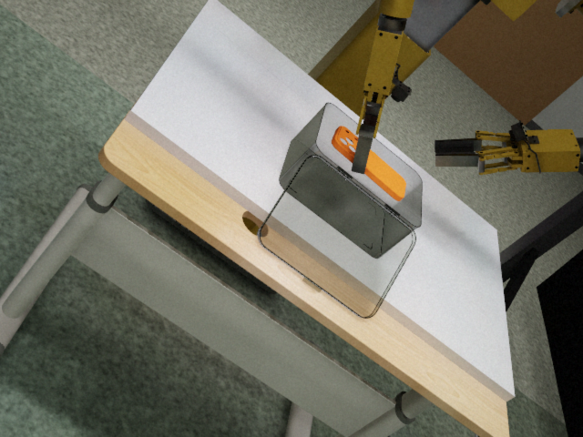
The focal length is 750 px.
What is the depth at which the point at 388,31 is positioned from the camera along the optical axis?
3.621 feet

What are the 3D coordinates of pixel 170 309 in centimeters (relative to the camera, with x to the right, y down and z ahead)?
(-22.5, 16.9, 138.9)

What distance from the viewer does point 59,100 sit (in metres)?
1.987

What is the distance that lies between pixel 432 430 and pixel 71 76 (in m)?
1.441

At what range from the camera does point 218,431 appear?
165.2 centimetres

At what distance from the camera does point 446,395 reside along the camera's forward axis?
119.3 cm

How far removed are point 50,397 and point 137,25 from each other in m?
1.419

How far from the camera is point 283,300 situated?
208.1 centimetres

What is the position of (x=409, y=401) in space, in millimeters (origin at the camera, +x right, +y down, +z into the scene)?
(226, 349, 1425)

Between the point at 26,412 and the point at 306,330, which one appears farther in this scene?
the point at 306,330

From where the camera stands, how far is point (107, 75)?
2.194 metres

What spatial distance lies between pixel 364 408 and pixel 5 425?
2.206ft

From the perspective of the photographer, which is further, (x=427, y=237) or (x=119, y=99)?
(x=119, y=99)

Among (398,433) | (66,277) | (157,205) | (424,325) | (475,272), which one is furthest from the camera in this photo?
(398,433)

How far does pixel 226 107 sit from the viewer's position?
49.39 inches

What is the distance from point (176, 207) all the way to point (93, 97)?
1157 millimetres

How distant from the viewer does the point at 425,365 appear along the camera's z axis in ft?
3.959
